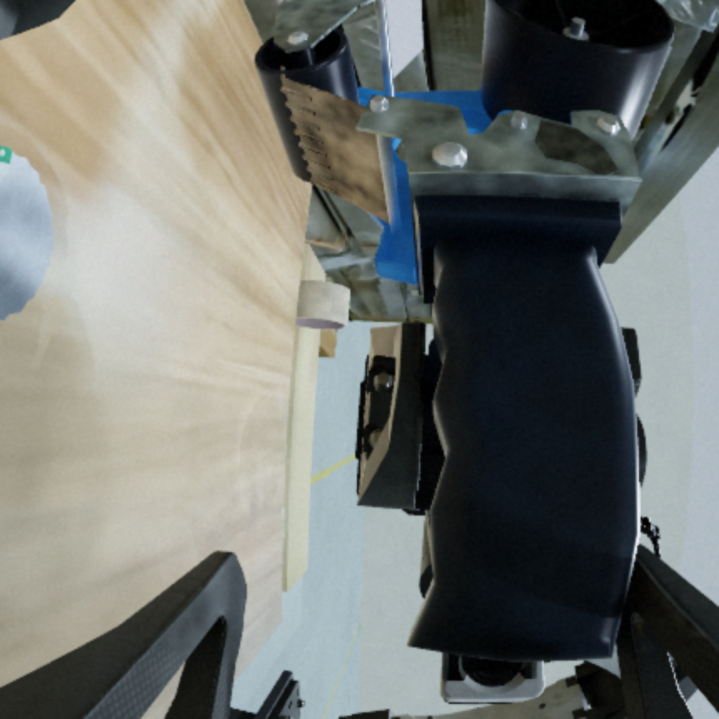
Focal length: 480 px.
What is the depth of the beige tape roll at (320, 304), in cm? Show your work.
Actual size ≈ 6.7 cm
Opposite edges: (297, 302), (348, 307)
Size in the image = sqrt((348 - 297)^2 + (307 - 302)^2) = 51 px
Depth = focal length * actual size / size in the image = 480 * 6.7 / 51 = 63.1 cm
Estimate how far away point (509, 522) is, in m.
0.084
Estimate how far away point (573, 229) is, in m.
0.104
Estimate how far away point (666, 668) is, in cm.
7.4
